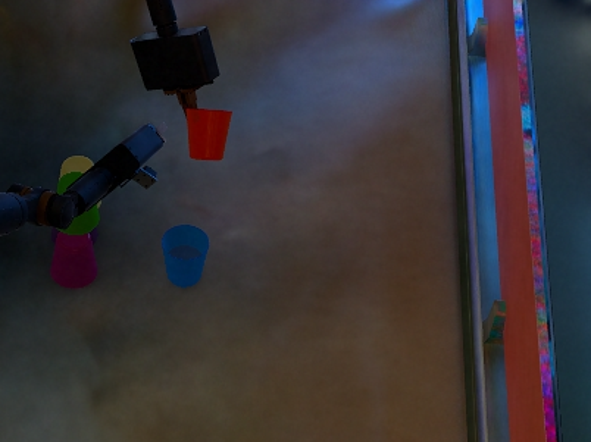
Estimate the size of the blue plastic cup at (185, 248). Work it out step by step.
Actual span ≈ 10.5 cm
Edge pixels: (185, 224), (185, 287)
Apparent span = 287 − 224 = 63 px
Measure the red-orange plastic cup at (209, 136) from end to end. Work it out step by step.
Actual span ≈ 8.4 cm
Edge pixels: (209, 110), (209, 159)
Apparent span = 159 − 110 = 49 px
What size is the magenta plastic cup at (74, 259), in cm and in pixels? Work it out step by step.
Actual span ≈ 7.0 cm
Edge pixels: (52, 259), (95, 259)
Apparent span = 95 − 52 = 43 px
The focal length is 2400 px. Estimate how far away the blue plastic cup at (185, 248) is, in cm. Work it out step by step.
Distance = focal length × actual span ÷ apparent span = 2400 × 10.5 ÷ 63 = 400.0 cm
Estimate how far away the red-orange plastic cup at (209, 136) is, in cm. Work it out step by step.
Distance = focal length × actual span ÷ apparent span = 2400 × 8.4 ÷ 49 = 411.4 cm
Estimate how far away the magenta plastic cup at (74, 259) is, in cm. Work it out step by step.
Distance = focal length × actual span ÷ apparent span = 2400 × 7.0 ÷ 43 = 390.7 cm
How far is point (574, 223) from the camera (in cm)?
416.4
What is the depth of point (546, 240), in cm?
413.8
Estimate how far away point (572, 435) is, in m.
3.837
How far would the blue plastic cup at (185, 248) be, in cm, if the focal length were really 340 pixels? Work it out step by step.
Distance = focal length × actual span ÷ apparent span = 340 × 10.5 ÷ 63 = 56.7 cm
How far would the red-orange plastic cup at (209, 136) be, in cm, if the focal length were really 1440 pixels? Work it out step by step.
Distance = focal length × actual span ÷ apparent span = 1440 × 8.4 ÷ 49 = 246.9 cm
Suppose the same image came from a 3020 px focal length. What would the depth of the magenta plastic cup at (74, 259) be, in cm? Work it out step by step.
Distance = focal length × actual span ÷ apparent span = 3020 × 7.0 ÷ 43 = 491.6 cm
